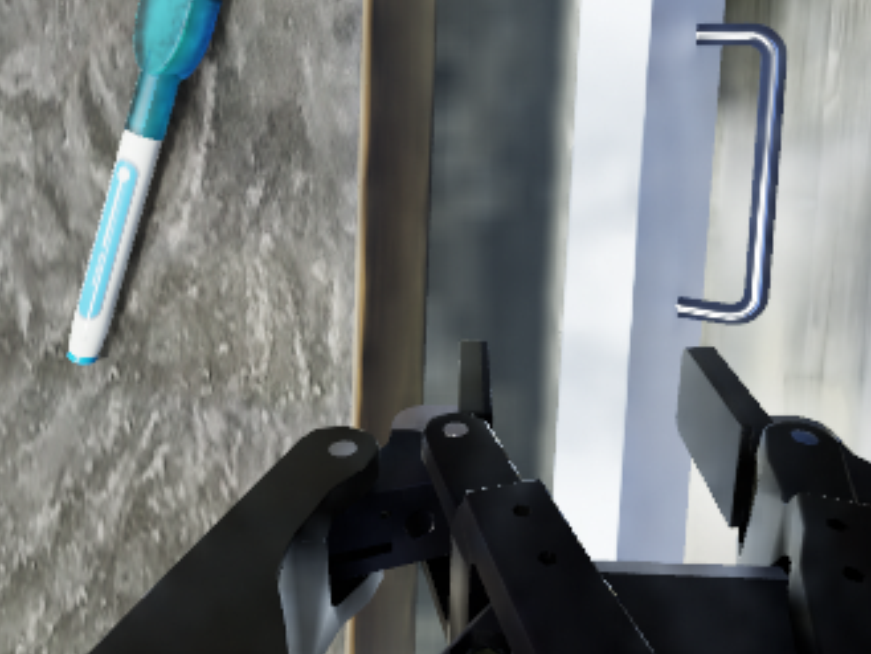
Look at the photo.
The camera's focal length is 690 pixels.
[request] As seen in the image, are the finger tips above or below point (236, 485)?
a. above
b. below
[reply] a
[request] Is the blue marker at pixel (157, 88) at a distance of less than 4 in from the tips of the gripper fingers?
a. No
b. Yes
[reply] a
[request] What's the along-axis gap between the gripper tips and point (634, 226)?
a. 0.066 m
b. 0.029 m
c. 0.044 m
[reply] b
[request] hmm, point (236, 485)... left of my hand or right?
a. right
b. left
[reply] b
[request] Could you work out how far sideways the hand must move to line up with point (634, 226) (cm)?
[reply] right 1.7 cm
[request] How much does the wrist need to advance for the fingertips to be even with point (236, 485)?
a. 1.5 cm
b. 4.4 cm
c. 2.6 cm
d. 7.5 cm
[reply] a
